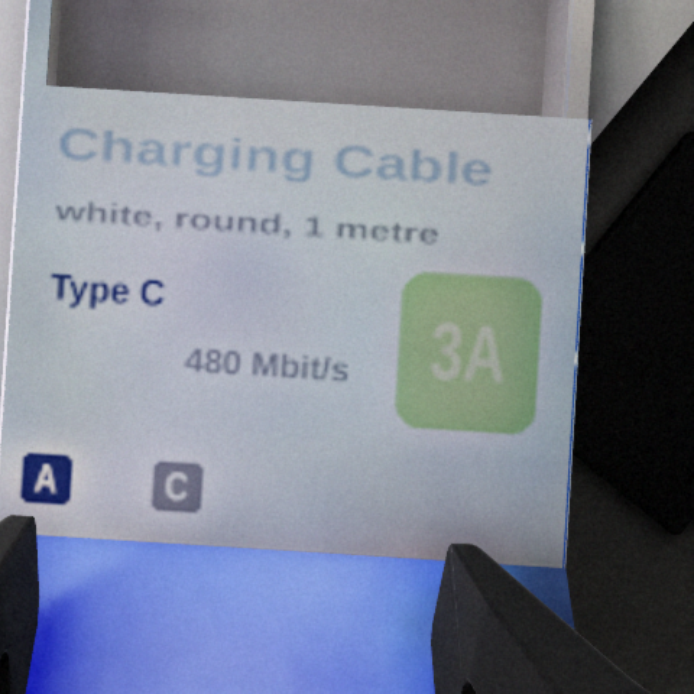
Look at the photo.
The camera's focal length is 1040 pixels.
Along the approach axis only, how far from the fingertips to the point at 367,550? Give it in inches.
About 0.4 in.
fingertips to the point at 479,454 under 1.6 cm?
No.
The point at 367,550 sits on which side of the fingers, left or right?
Right.
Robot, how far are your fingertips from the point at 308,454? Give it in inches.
About 0.7 in.
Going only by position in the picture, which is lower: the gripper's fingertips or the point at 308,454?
The gripper's fingertips.
